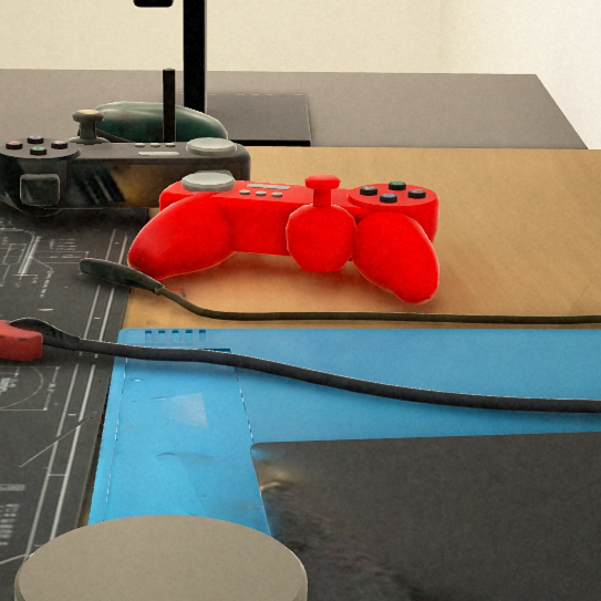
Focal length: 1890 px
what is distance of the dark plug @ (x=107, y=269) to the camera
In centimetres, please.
Approx. 99.2 cm.

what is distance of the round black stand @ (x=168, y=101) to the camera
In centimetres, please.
Approx. 119.7 cm.

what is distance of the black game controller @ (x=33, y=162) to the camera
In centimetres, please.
Approx. 106.5 cm.

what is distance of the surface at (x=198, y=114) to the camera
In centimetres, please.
Approx. 147.5 cm.

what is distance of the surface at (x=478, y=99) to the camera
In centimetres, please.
Approx. 187.3 cm.

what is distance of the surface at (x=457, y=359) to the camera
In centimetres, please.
Approx. 89.1 cm.

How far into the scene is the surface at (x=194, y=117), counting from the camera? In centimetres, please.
Approx. 145.2 cm.

